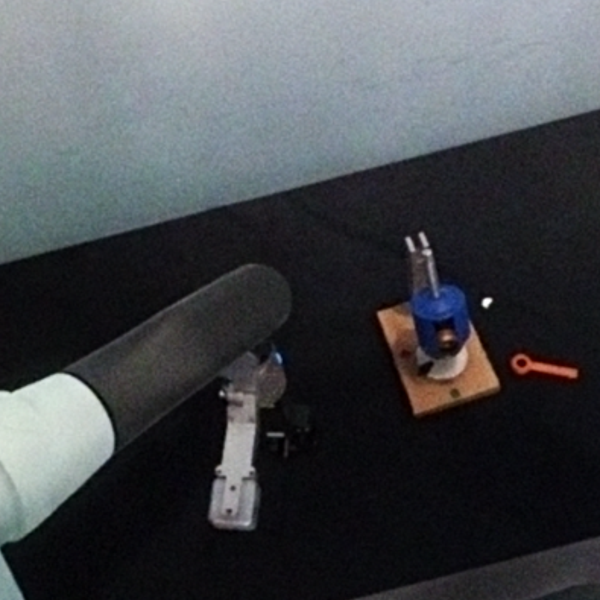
- Is it the case that the point at column 32, row 457 lies farther from the camera than the point at column 284, row 169?
(A) No
(B) Yes
- (A)
- the depth at the point at column 421, row 138?
(A) 24 in
(B) 43 in
- (B)
- Give the depth of the point at column 420, row 126 relative to the camera.
(A) 12 in
(B) 22 in
(C) 42 in
- (C)
- Give me the direct distance from the point at column 284, row 169 to the point at column 421, row 138.
(A) 2 in
(B) 4 in
(C) 9 in
- (C)
- From where this photo was taken, how far away is the point at column 574, row 205?
(A) 39 in
(B) 18 in
- (A)
